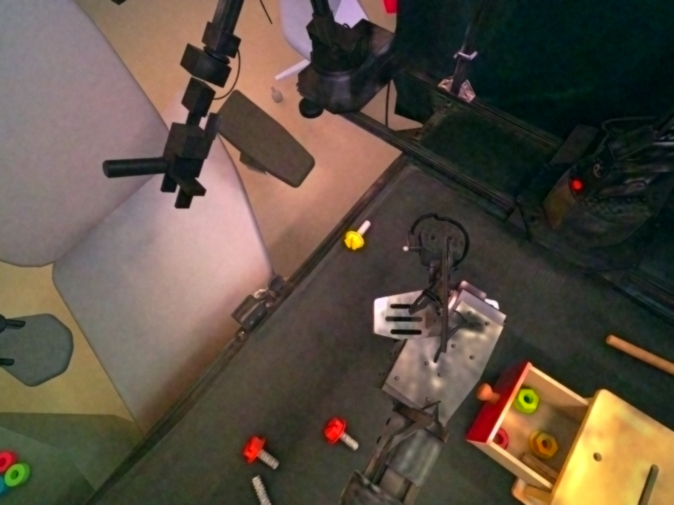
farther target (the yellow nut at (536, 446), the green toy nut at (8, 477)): green toy nut
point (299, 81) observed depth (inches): 31
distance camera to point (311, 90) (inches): 30
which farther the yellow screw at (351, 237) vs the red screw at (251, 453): yellow screw
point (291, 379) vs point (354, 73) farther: point (354, 73)
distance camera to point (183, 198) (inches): 23
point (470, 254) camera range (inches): 25
